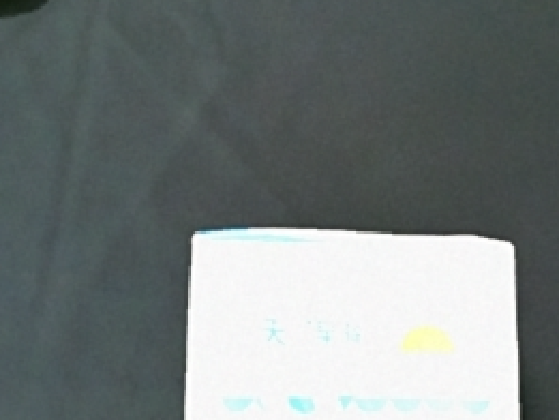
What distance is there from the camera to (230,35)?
0.200m

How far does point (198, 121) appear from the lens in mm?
199

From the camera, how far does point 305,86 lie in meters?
0.191

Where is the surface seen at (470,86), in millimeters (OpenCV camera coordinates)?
(78, -50, 176)

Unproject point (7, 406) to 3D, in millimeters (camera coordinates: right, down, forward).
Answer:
(-94, 70, 204)

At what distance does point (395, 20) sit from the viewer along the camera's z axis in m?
0.185

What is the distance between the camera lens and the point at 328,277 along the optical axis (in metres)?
0.093

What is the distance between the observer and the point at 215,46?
0.658 ft

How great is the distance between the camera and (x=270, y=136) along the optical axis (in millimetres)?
192

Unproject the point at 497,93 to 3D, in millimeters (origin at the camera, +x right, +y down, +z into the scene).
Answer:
(89, -48, 173)

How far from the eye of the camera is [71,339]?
20.1 cm

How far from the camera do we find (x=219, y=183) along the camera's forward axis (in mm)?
195
